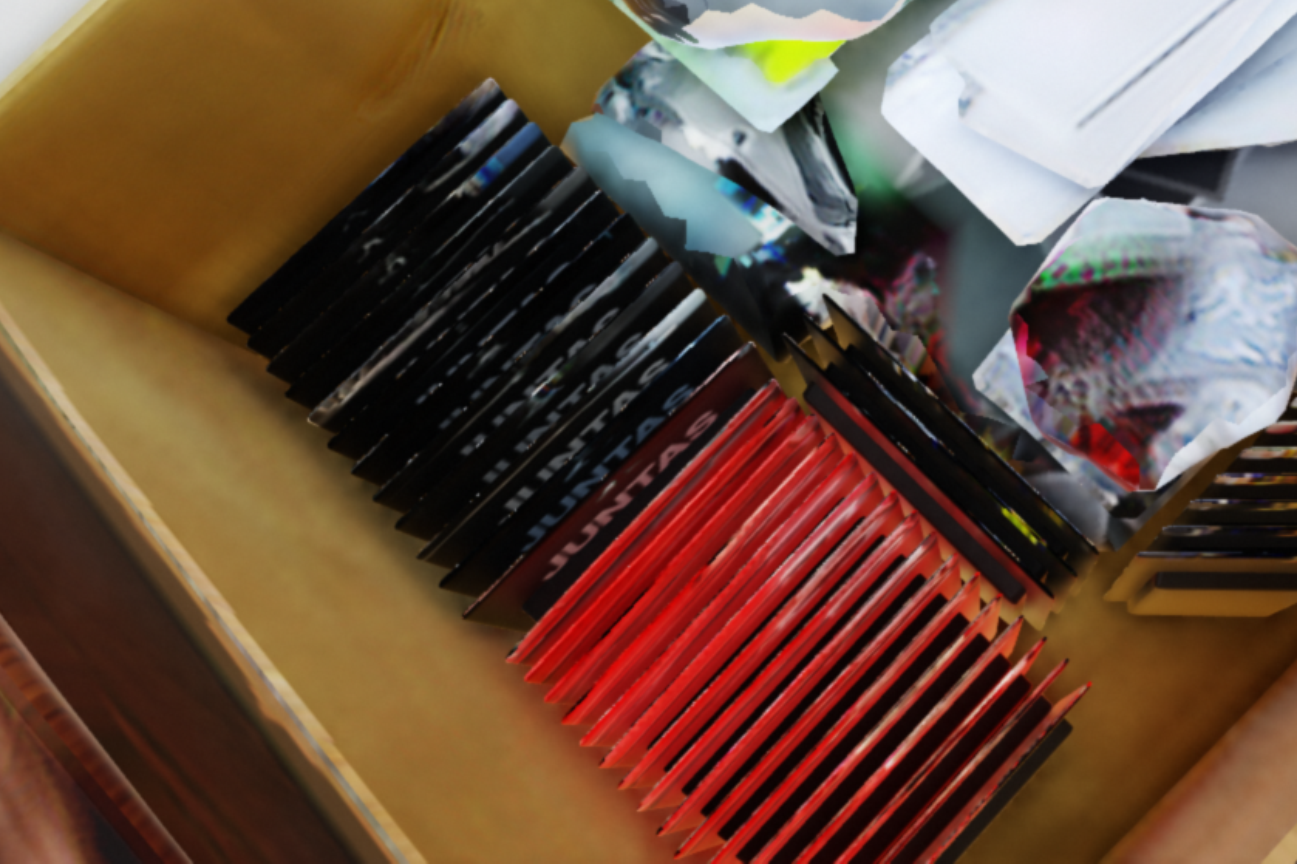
The physical width of the crumpled packet at [1208, 305] comes out to 8.2 cm.
